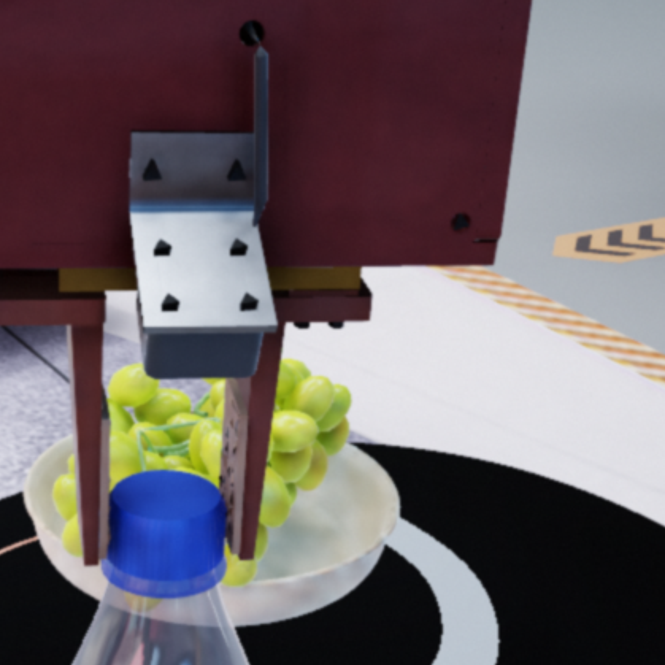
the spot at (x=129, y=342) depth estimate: 2087 mm
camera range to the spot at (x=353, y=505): 858 mm
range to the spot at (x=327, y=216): 341 mm
